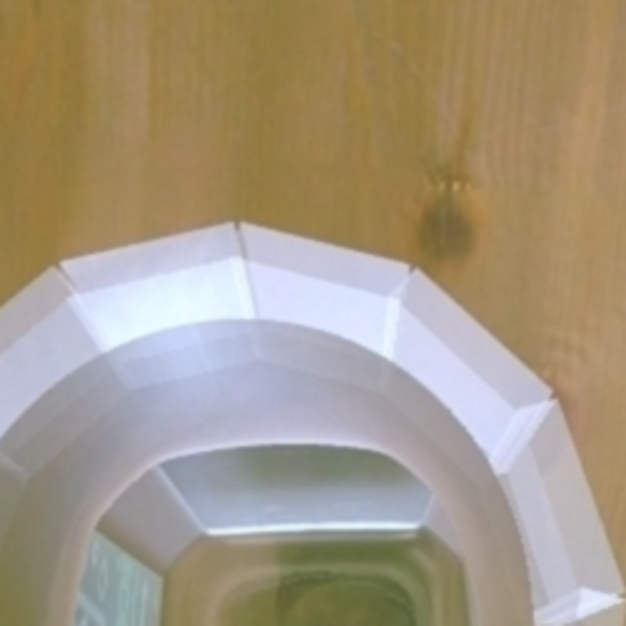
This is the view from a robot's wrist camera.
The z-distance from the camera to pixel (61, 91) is 240 mm.
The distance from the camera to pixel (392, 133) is 241 mm.
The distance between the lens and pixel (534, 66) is 235 mm.
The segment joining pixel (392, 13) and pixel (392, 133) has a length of 28 mm.
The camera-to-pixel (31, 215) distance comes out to 251 mm.
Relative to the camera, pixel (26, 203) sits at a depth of 250 mm.
